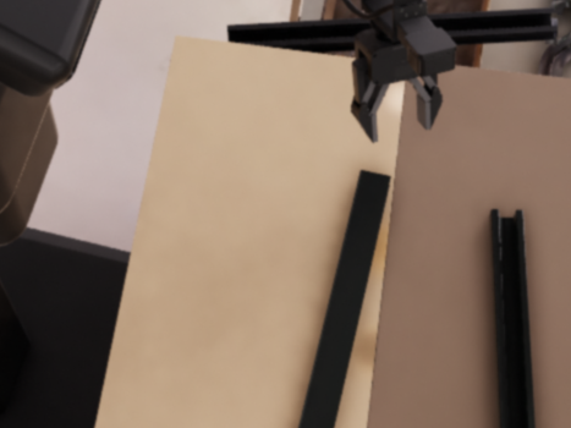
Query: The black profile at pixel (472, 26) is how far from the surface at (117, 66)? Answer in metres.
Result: 1.22
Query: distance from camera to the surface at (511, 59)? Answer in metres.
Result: 2.00
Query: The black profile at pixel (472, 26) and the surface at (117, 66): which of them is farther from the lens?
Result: surface at (117, 66)
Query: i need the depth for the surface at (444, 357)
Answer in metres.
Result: 1.55
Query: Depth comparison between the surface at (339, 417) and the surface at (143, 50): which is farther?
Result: surface at (143, 50)
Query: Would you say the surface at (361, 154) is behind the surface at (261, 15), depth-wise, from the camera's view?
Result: nope
